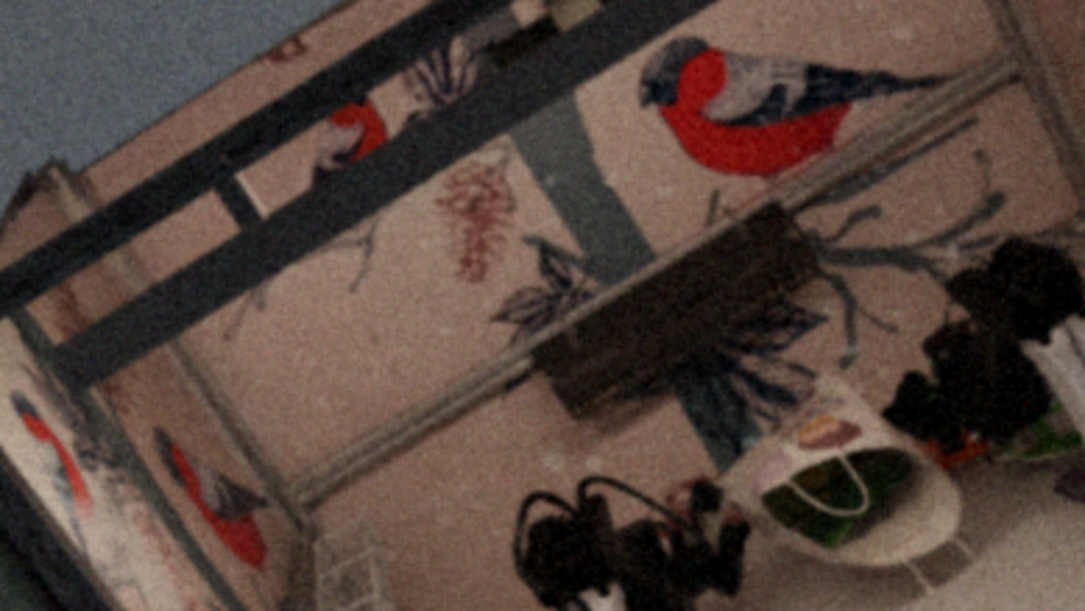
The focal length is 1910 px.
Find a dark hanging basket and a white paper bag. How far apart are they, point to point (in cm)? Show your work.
Dark hanging basket: pixel (776, 227), depth ≈ 263.4 cm
White paper bag: pixel (896, 531), depth ≈ 240.9 cm
Gap in the image plane ≈ 44.0 cm
Depth gap = 263.4 − 240.9 = 22.5 cm
Distance = √(gap in the image plane² + depth gap²) = √(44.0² + 22.5²) = 49.4 cm
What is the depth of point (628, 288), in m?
2.648
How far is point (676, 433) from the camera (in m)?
2.783
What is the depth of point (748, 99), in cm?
263.4
